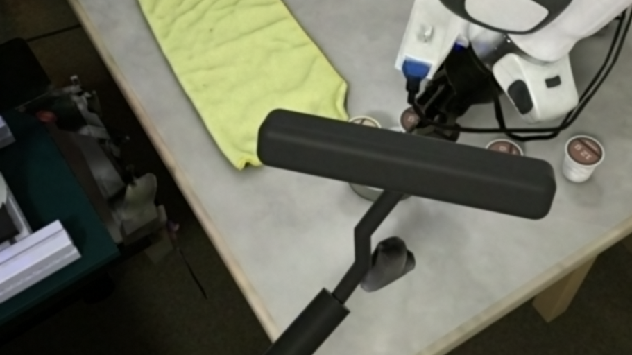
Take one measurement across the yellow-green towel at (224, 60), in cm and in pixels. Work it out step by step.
Actual size: about 20.0 cm
Endpoints: (182, 86), (294, 19)
Size in the image = sqrt((294 - 182)^2 + (86 - 19)^2) = 131 px
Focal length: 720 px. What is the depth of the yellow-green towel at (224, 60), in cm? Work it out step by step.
Distance = focal length * actual size / size in the image = 720 * 20.0 / 131 = 109.9 cm
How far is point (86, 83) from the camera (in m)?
2.037
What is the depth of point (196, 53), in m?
1.059
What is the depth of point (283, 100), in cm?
100.7
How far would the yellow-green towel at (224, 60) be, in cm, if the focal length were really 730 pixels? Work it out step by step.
Distance = focal length * actual size / size in the image = 730 * 20.0 / 131 = 111.5 cm
